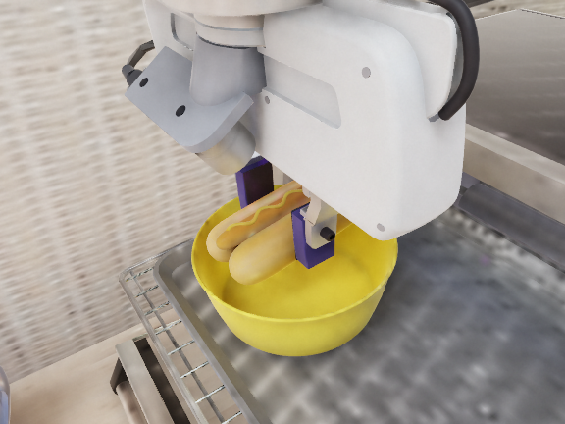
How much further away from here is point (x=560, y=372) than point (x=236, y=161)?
4.1 centimetres

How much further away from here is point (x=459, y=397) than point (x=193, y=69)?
3.8 centimetres

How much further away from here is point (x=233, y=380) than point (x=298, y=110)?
7.3 centimetres

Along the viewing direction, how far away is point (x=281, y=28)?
17.9 centimetres

